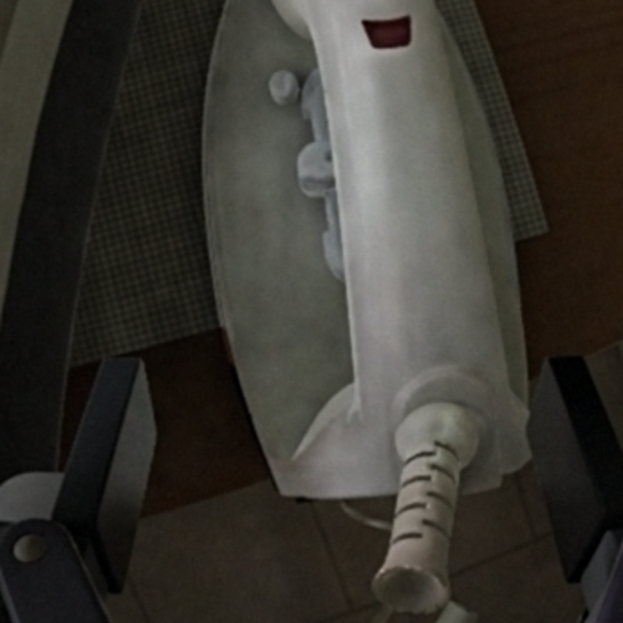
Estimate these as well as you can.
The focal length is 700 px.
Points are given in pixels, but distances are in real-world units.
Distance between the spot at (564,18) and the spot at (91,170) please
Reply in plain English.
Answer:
Estimated: 8.9 inches.
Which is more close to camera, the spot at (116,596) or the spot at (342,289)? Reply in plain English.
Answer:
Looks like the spot at (342,289).
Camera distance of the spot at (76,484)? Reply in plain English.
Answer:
Somewhere near 3.9 inches.
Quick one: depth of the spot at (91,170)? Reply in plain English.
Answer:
Looks like 7.3 inches.
